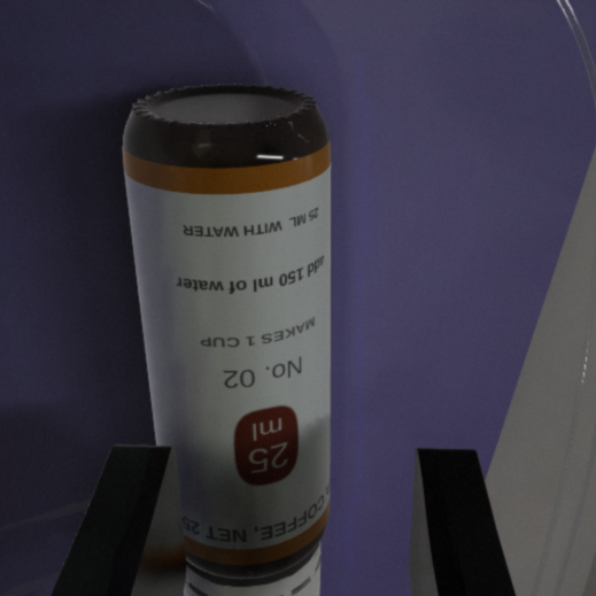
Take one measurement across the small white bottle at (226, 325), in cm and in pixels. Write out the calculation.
Actual size ≈ 6.4 cm
Edge pixels: (226, 84), (226, 577)
Size in pixels = 577 - 84 = 493 px
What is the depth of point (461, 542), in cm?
8.4
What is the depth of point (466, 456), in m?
0.097
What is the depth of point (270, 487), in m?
0.107
